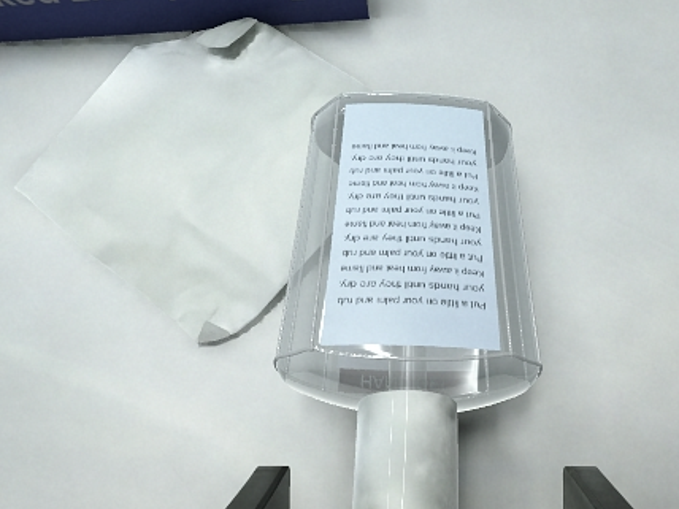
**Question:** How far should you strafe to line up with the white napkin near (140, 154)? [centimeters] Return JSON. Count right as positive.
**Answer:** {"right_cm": -11}

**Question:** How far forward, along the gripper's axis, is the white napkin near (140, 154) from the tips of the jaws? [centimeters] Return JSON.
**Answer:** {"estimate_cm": 10}

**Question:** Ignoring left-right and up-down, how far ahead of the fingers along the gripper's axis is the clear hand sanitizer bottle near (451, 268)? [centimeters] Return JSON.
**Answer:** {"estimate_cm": 3}

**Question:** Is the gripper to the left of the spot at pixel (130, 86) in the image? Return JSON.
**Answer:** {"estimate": false}

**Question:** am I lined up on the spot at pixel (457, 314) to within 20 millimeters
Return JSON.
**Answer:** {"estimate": false}

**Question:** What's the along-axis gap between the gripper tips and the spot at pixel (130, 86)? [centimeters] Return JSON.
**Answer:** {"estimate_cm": 12}

